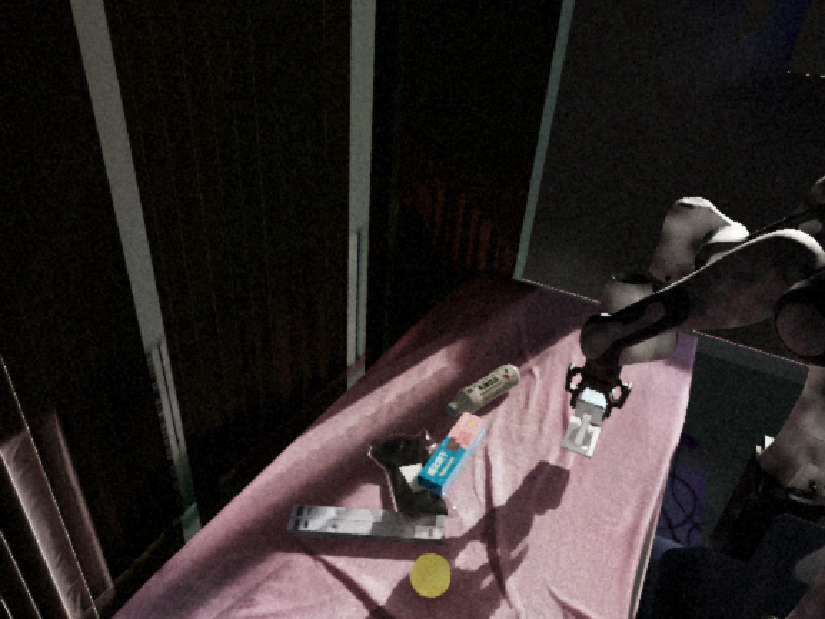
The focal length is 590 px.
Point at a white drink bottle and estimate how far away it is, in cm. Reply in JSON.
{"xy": [473, 400], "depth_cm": 137.8}
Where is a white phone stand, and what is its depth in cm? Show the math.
Pixel: (588, 435)
Endpoints: (575, 452), (592, 403)
Span in the image = sqrt((592 - 575)^2 + (452 - 403)^2) = 52 px
Physical span: about 11.3 cm
Depth = focal length * physical span / span in the image = 590 * 11.3 / 52 = 128.2 cm
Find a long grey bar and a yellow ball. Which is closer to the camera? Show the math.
Long grey bar: pixel (415, 532), depth: about 109.5 cm
Yellow ball: pixel (436, 581), depth: about 97.4 cm
Depths: 97.4 < 109.5
Answer: yellow ball
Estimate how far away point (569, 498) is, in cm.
122.6
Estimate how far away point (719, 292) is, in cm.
84.8
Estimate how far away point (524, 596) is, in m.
1.030
